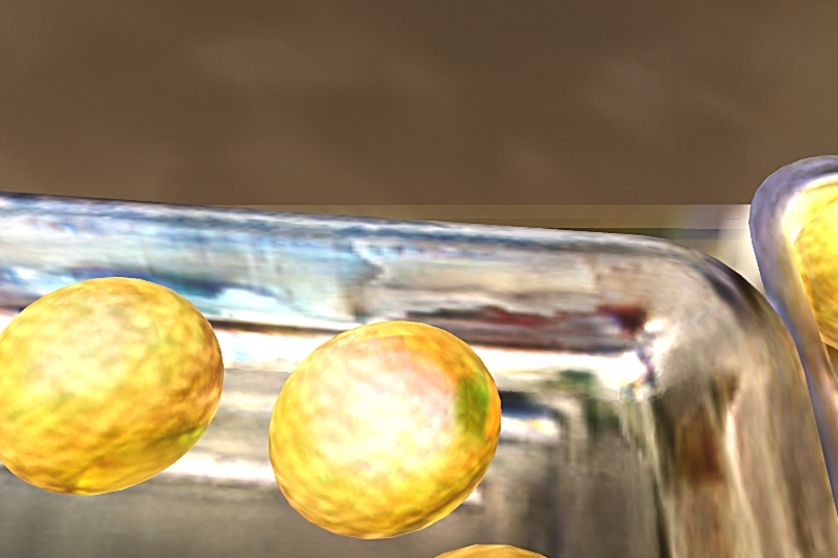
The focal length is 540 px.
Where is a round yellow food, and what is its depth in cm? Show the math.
Location: (381, 395)
Edge pixels: (268, 429), (500, 429)
Apparent size = 500 - 268 = 232 px
Actual size ≈ 5.5 cm
Depth = focal length * actual size / apparent size = 540 * 5.5 / 232 = 12.8 cm
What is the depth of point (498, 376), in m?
0.175
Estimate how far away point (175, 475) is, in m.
0.160
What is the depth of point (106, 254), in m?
0.165
